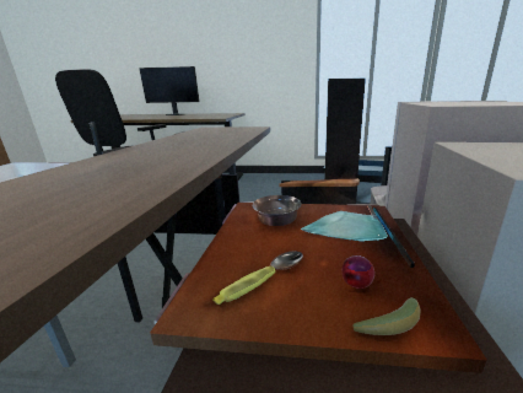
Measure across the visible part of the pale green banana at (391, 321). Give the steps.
Real size ≈ 6.6 cm
Opposite edges: (365, 334), (419, 309)
Size in pixels = √((419 − 365)² + (334 − 309)²) = 60 px
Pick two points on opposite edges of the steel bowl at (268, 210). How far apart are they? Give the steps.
Real size ≈ 8.7 cm
Opposite edges: (256, 210), (297, 210)
Size in pixels = 297 − 256 = 41 px
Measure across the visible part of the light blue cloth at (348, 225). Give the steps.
Real size ≈ 13.3 cm
Opposite edges: (315, 221), (385, 230)
Size in pixels = √((385 − 315)² + (230 − 221)²) = 71 px
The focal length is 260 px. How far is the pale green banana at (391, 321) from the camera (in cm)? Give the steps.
Depth = focal length × real size / size in pixels = 260 × 6.6 / 60 = 28.6 cm
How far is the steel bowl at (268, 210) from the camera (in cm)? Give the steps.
Depth = focal length × real size / size in pixels = 260 × 8.7 / 41 = 55.2 cm
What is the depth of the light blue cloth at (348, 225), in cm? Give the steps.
Depth = focal length × real size / size in pixels = 260 × 13.3 / 71 = 48.7 cm
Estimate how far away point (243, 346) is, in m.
0.28
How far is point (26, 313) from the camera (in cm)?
10.9
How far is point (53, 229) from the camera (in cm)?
16.4
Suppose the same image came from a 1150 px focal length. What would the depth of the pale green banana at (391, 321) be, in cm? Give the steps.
Depth = focal length × real size / size in pixels = 1150 × 6.6 / 60 = 126.5 cm
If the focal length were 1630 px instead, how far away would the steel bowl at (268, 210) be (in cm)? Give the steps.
Depth = focal length × real size / size in pixels = 1630 × 8.7 / 41 = 345.9 cm
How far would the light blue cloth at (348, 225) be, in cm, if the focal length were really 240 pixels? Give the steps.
Depth = focal length × real size / size in pixels = 240 × 13.3 / 71 = 45.0 cm
